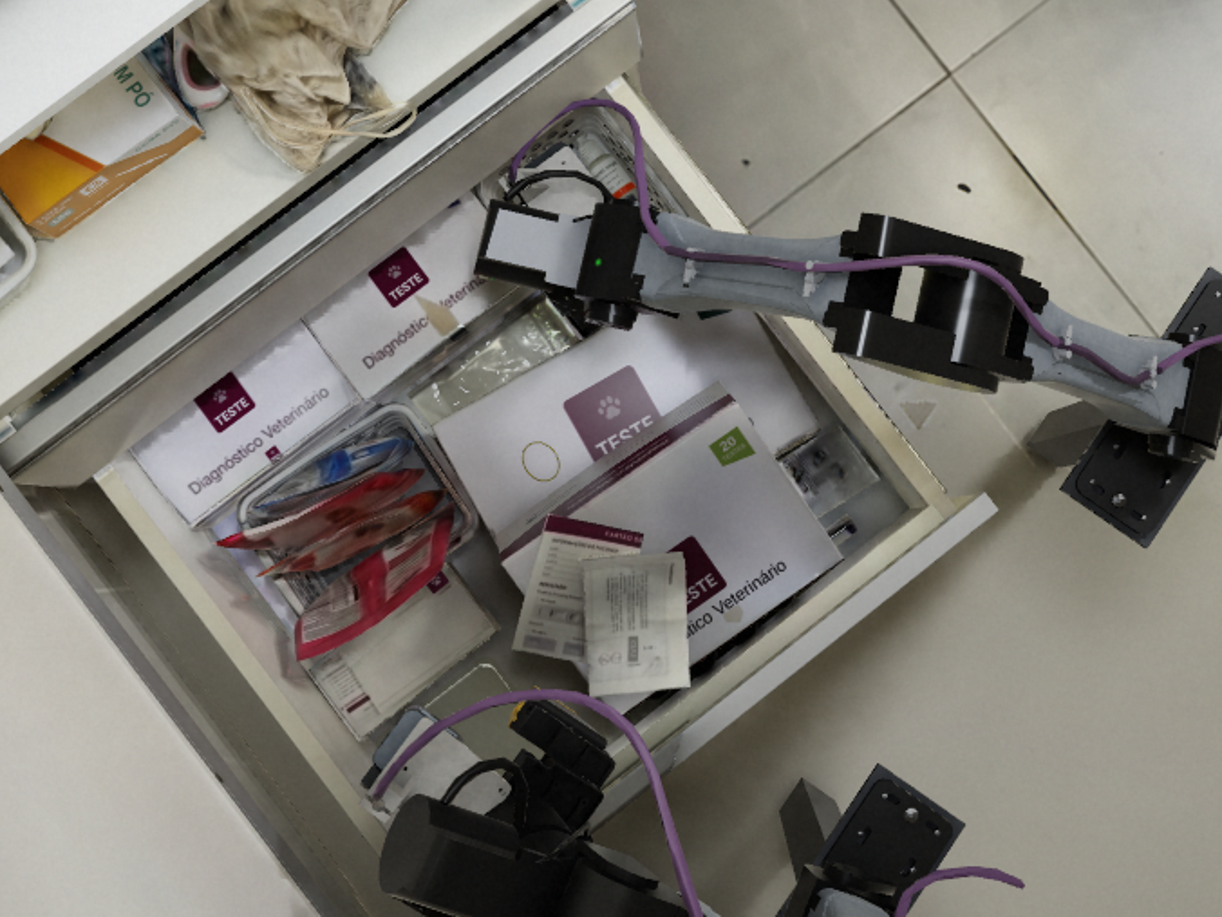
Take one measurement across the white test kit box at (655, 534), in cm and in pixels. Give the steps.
Real size ≈ 17.1 cm
Edge pixels: (601, 457), (730, 640)
Size in pixels = √((730 - 601)² + (640 - 457)²) = 224 px
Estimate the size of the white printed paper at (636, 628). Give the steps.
Real size ≈ 10.4 cm
Edge pixels: (633, 557), (640, 692)
Size in pixels = √((640 - 633)² + (692 - 557)²) = 135 px
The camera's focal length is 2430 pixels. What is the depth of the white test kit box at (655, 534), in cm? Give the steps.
Distance = focal length × real size / size in pixels = 2430 × 17.1 / 224 = 185.5 cm
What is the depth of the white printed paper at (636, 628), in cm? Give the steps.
Distance = focal length × real size / size in pixels = 2430 × 10.4 / 135 = 187.2 cm
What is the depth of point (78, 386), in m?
1.574
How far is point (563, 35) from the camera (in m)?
1.610
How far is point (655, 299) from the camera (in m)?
1.631
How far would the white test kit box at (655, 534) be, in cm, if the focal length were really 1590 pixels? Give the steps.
Distance = focal length × real size / size in pixels = 1590 × 17.1 / 224 = 121.4 cm
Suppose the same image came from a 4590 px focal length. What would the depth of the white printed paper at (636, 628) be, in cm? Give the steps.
Distance = focal length × real size / size in pixels = 4590 × 10.4 / 135 = 353.6 cm
